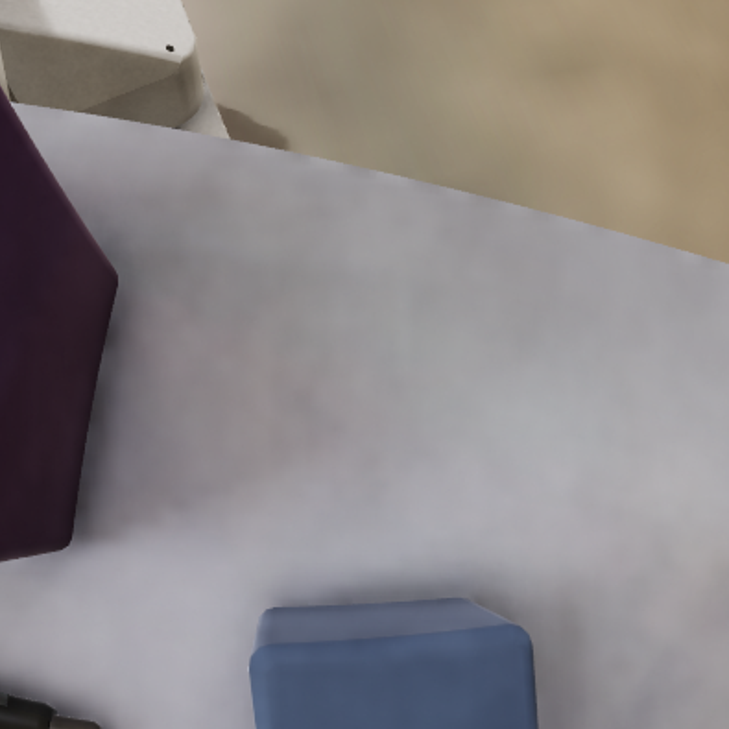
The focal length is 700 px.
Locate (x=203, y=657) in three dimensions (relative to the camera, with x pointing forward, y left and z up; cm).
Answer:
(13.6, 3.5, -6.1)

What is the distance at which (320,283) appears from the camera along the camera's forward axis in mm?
143

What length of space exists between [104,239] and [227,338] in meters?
0.034

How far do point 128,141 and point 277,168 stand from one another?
1.33 inches

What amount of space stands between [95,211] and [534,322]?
0.096 meters

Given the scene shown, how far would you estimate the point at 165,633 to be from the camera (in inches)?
5.38

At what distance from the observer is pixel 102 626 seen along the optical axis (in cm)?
13.6

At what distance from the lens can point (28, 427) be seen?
0.105m

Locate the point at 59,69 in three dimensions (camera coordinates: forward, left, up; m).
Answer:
(0.598, 0.303, 0.275)

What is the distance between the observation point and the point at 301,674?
0.323 ft

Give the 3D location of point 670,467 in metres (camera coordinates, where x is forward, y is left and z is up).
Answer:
(0.143, -0.067, -0.024)

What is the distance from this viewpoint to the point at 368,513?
0.458 ft

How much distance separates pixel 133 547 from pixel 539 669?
8.8cm

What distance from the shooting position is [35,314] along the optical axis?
10.0 centimetres

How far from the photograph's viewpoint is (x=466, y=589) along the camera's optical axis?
0.139m

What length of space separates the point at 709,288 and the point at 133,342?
12.9cm

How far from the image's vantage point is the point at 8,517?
0.331 ft

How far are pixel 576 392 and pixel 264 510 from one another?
0.069 metres
